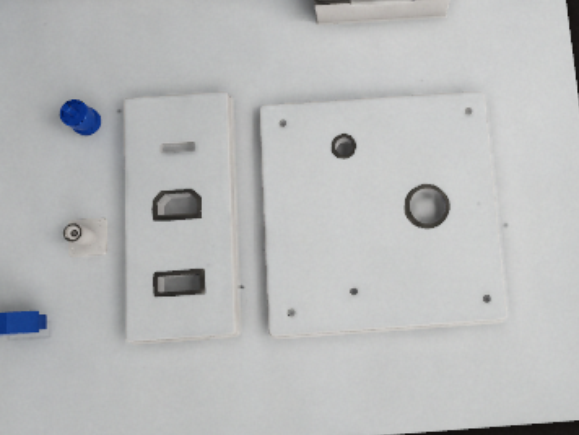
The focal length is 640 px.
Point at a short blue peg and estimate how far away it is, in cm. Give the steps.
Position in the image: (87, 121)
Edges: (61, 106), (99, 129)
Size in pixels = sqrt((99 - 61)^2 + (129 - 106)^2) = 44 px
Actual size ≈ 2.2 cm
Distance = focal length * actual size / size in pixels = 640 * 2.2 / 44 = 32.0 cm
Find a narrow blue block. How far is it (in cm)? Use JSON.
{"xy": [21, 318], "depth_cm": 28.1}
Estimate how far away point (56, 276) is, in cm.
30.3
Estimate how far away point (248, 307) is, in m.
0.302
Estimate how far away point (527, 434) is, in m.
0.301
